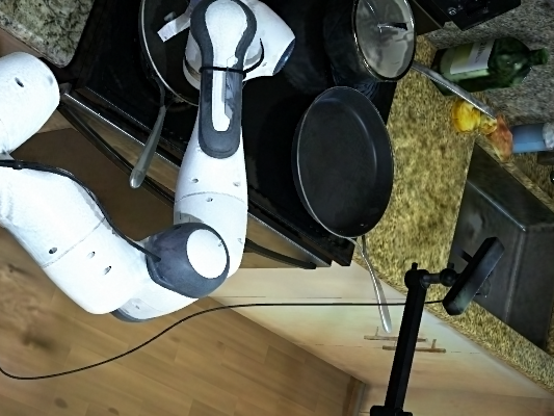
In this picture, how far from the camera is the frying pan near (333, 131)? Measure in metres. Roughly is fine.
~2.3 metres
what is distance of the cooking pot near (337, 33) to the camera
Measure in metres. Roughly is fine.
~2.2 metres
the camera and the green bottle near (497, 58) less than 1 metre apart? Answer yes or no.
No
Can you tell if the surface at (401, 363) is more than 1 metre away from the camera? Answer yes or no.
Yes
Can you tell me whether the surface at (399, 313) or the surface at (362, 179) is closer to the camera?
The surface at (362, 179)
From the camera's point of view, which is nearer: the surface at (530, 50) or the surface at (243, 237)?
The surface at (243, 237)
Let me know the depth of the surface at (374, 311). Measure in metres. Roughly is fine.
~2.9 metres
Along the viewing direction, how far away is the surface at (164, 326)? Measure in metres. Roughly is fine.
~3.2 metres
